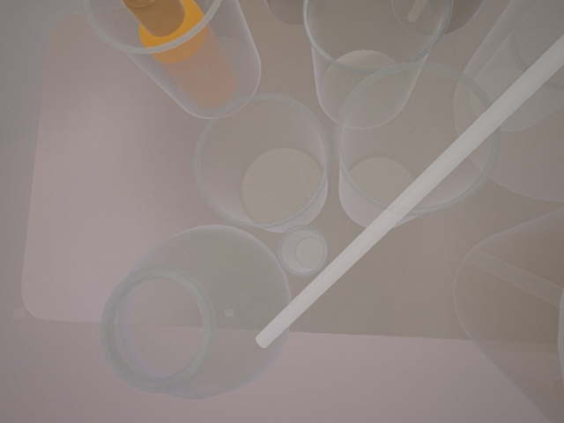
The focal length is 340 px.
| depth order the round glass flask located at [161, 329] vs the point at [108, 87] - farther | point at [108, 87] |
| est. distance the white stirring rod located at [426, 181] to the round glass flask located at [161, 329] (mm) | 122 |
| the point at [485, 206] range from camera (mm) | 155 |
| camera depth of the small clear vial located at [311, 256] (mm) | 164 |
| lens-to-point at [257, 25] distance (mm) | 186 |
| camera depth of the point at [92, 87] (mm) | 198 |
